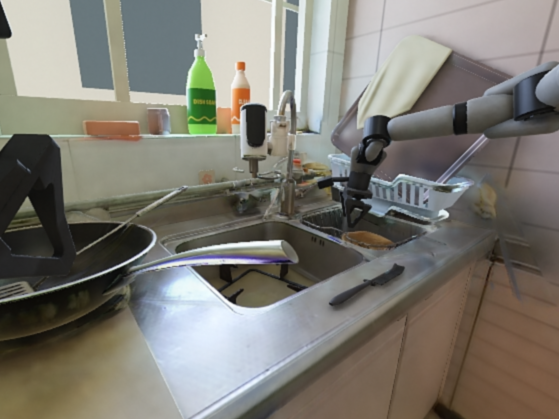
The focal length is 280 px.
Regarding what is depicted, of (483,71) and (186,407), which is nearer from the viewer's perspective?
(186,407)

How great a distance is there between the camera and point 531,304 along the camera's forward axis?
832 mm

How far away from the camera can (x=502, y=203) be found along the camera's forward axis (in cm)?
84.2

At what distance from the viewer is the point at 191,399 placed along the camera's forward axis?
29.1 cm

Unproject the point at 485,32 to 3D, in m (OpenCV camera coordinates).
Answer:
(0.547, -0.475, 0.807)

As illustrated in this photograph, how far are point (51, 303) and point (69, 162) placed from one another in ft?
1.492

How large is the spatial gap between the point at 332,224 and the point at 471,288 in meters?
0.463

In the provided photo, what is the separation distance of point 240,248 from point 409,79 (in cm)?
86.0

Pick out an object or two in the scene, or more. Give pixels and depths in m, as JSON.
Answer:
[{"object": "tap water filter", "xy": [251, 141], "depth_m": 0.640}, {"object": "green dish soap bottle", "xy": [199, 122], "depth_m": 0.812}, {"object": "plastic dish basket", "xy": [378, 204], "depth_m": 0.979}, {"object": "cream dish cloth", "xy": [399, 94], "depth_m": 0.912}, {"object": "black scrub brush", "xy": [341, 299], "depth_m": 0.465}]

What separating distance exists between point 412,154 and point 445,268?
1.293 ft

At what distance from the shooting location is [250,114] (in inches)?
25.27

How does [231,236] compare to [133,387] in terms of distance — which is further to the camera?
[231,236]

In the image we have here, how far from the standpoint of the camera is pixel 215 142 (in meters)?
0.850

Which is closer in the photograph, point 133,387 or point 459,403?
point 133,387

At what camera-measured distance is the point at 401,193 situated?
2.940 feet

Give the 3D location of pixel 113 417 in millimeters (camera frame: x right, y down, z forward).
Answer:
(-159, 198, 259)

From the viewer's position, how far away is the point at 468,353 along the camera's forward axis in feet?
3.188

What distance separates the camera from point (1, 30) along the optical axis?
5.50 inches
